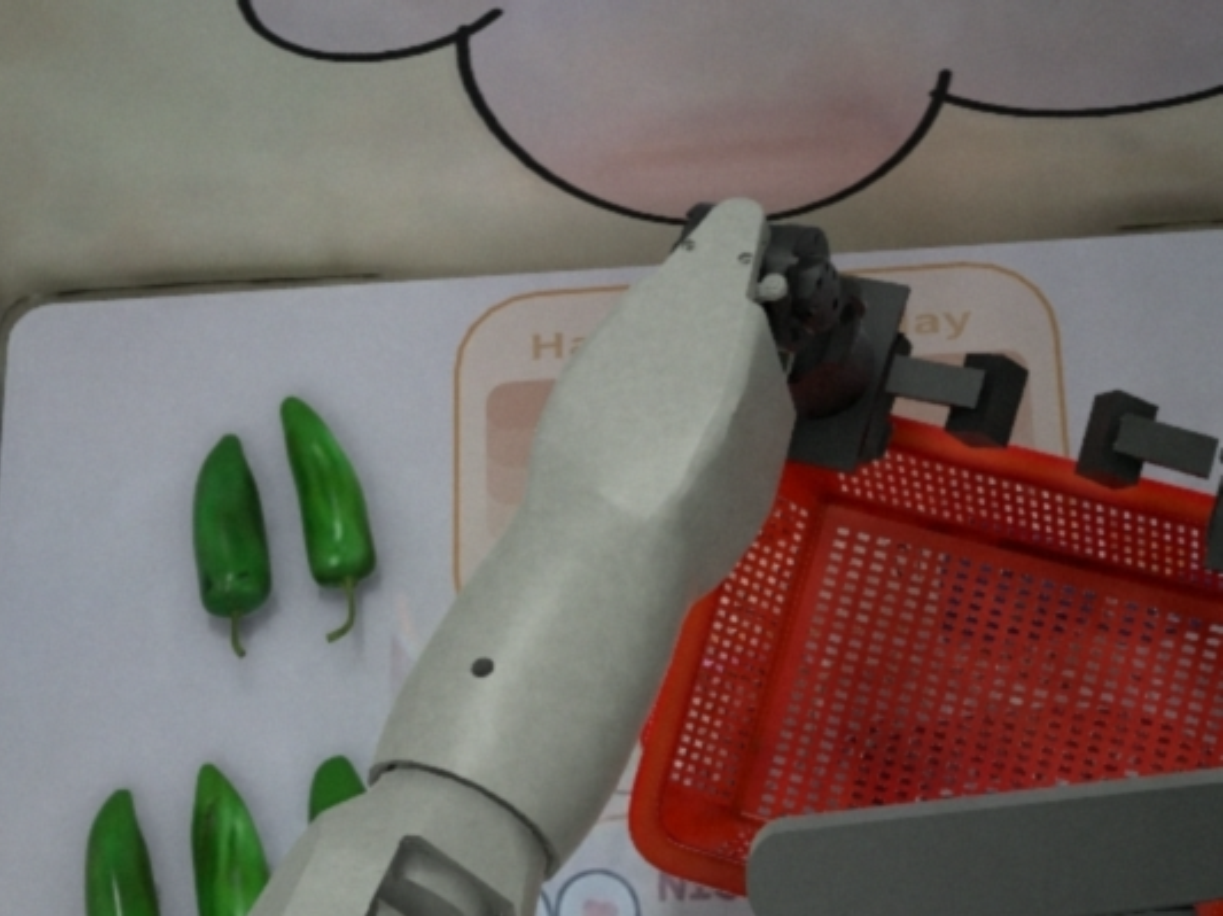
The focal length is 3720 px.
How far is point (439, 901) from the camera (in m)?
1.600
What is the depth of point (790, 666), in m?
2.055
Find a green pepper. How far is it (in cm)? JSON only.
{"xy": [226, 483], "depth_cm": 216.0}
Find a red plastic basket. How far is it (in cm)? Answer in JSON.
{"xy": [691, 816], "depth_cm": 199.9}
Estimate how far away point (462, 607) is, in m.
1.663
